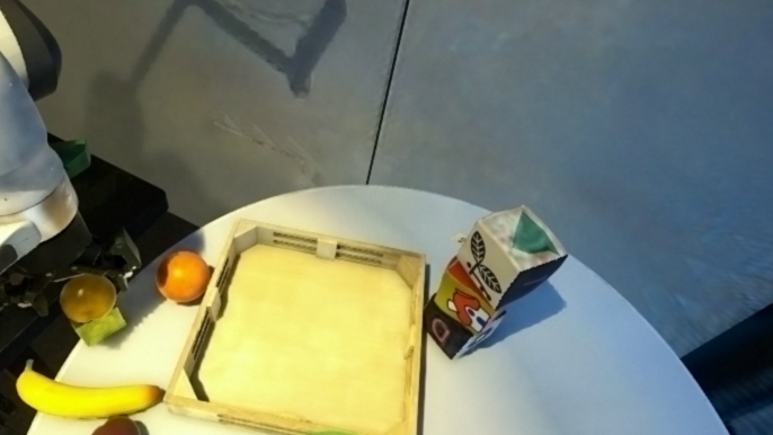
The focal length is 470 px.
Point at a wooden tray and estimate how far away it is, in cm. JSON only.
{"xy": [304, 337], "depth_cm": 66.6}
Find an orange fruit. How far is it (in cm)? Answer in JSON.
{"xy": [181, 284], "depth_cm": 63.8}
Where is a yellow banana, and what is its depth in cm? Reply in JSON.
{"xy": [88, 405], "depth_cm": 55.0}
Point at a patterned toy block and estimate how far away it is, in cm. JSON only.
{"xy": [455, 281], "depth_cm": 57.8}
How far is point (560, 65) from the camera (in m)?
0.921
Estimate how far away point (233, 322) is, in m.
0.669
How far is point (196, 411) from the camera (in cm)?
55.9
